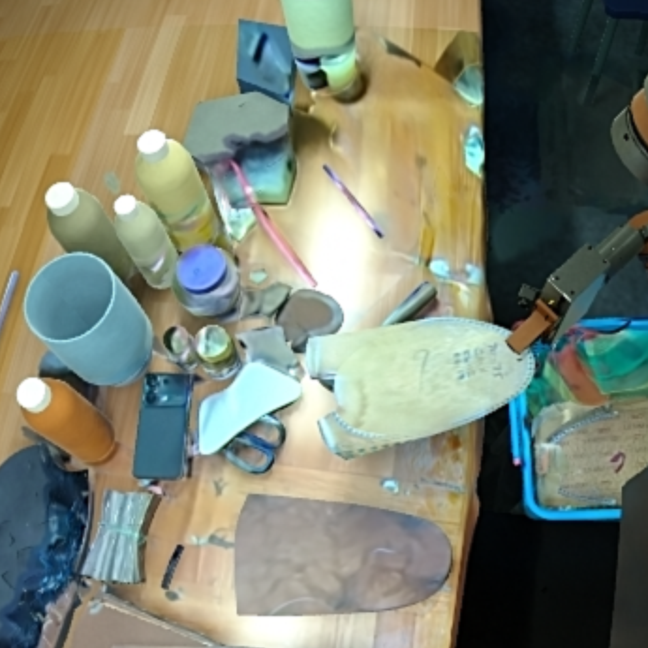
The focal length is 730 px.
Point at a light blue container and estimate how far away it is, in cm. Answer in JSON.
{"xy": [77, 320], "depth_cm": 106.7}
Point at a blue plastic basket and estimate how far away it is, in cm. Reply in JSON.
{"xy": [577, 515], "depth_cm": 99.7}
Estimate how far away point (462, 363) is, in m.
0.92
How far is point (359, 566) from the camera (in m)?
0.92
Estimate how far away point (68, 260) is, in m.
0.95
